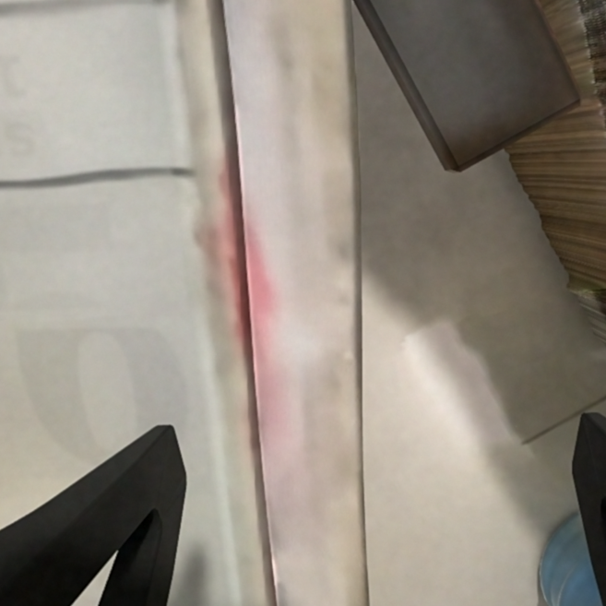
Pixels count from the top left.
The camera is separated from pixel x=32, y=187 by 21.1 cm.
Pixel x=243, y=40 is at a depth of 15.5 cm.
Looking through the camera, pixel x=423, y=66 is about 17.7 cm away.
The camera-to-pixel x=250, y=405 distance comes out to 22.3 cm.
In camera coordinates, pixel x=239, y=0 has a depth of 15.3 cm.
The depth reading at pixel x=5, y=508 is 24.3 cm.
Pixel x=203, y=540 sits 23.9 cm from the camera.
